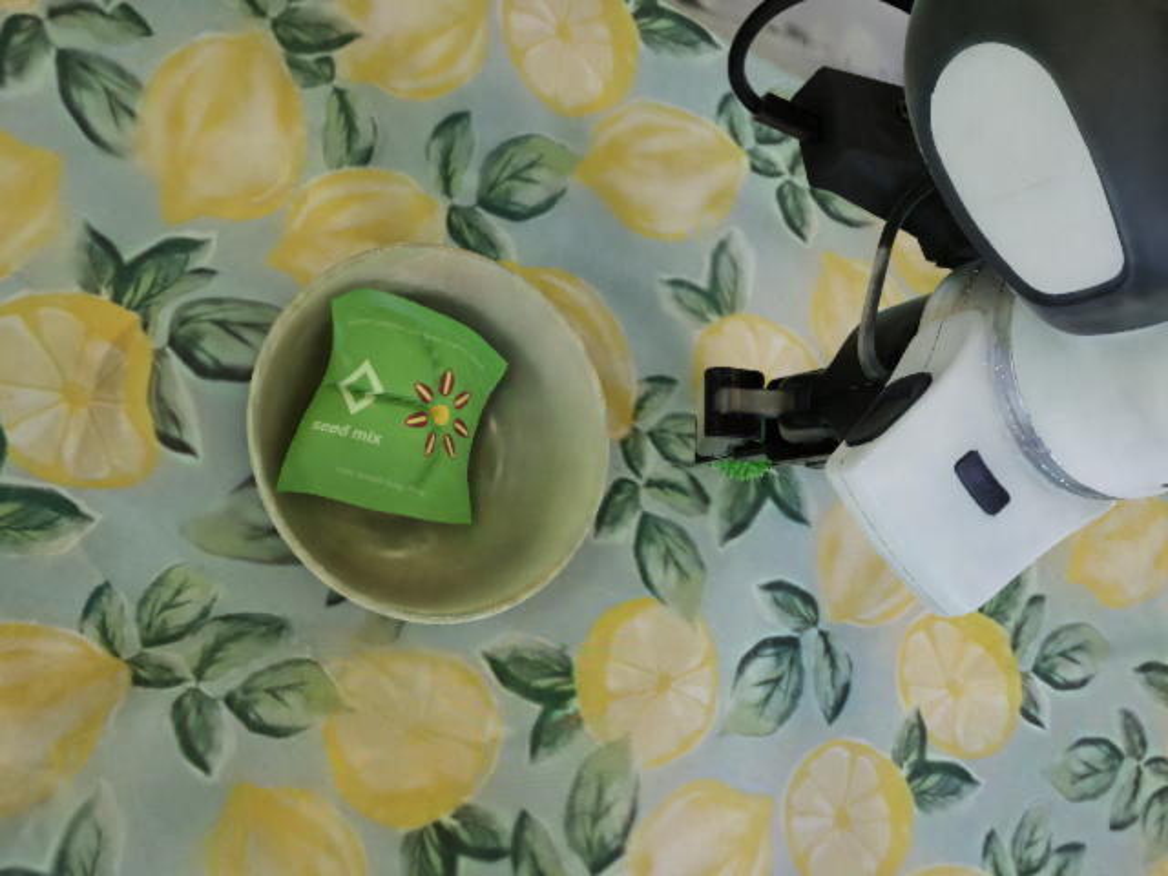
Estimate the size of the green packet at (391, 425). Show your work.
Physical span: about 8.4 cm
Endpoints: (372, 508), (420, 304)
Span in pixels = sqrt((420 - 372)^2 + (508 - 304)^2) = 210 px
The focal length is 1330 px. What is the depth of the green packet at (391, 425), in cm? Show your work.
Distance = focal length * physical span / span in pixels = 1330 * 8.4 / 210 = 53.2 cm
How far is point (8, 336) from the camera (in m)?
0.500
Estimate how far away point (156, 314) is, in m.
0.527
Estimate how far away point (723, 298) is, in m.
0.649
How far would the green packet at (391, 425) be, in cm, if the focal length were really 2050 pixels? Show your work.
Distance = focal length * physical span / span in pixels = 2050 * 8.4 / 210 = 82.0 cm
